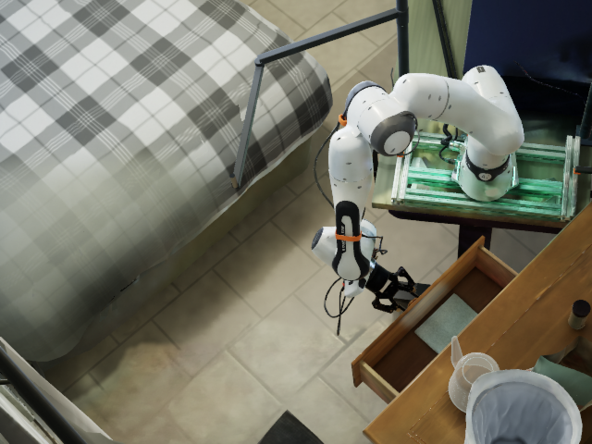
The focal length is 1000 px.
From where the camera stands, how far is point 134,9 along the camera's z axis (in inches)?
132.74

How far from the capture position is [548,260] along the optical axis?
262.1cm

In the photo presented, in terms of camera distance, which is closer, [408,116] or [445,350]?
[408,116]

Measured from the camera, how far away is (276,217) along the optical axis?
3786 millimetres

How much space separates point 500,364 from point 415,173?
656 mm

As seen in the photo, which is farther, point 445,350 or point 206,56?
point 206,56

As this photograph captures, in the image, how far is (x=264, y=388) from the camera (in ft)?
11.32

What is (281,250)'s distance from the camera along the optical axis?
3.71m

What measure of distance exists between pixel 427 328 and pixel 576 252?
46.7cm

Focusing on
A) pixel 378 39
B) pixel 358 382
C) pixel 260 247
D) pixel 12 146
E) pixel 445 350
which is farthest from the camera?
pixel 378 39

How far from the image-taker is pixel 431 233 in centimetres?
368.5

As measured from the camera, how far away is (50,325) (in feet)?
9.98

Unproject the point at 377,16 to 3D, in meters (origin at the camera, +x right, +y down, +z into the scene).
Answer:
(0.225, -0.567, 2.744)

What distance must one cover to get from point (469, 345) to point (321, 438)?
980 millimetres

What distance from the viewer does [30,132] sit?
315.7 cm

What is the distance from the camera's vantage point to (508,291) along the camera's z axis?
258.8 centimetres

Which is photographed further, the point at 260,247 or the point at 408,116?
the point at 260,247

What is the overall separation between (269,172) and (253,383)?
29.73 inches

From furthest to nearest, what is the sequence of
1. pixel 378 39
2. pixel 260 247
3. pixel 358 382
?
pixel 378 39
pixel 260 247
pixel 358 382

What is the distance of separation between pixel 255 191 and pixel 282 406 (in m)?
0.79

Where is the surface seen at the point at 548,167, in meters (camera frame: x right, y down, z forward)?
(0.727, -0.156, 2.875)

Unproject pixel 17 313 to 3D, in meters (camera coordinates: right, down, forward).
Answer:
(-0.838, 0.274, 2.995)

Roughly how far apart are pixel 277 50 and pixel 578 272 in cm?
99.9
